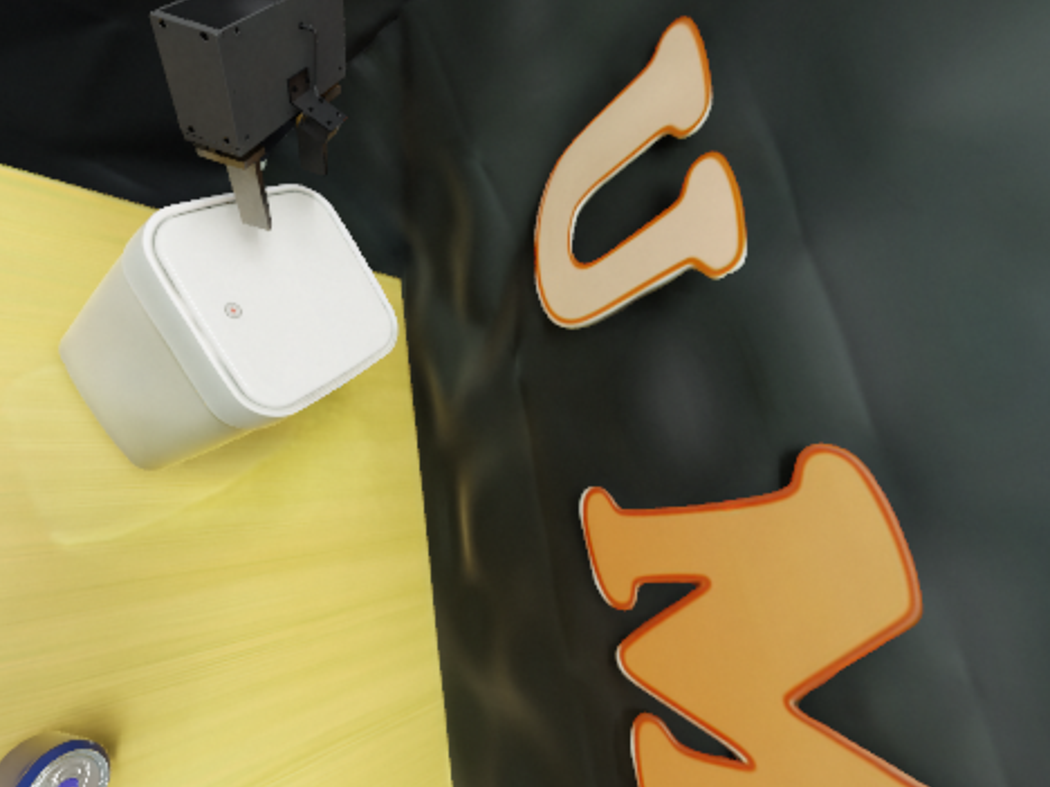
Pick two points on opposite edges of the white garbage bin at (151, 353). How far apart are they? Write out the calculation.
Actual size ≈ 35.1 cm
Edges: (83, 398), (351, 237)
Apparent size = √((351 - 83)² + (398 - 237)²) = 313 px
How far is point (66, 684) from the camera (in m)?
0.545
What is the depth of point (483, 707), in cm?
79.2
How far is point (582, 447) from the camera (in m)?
0.619
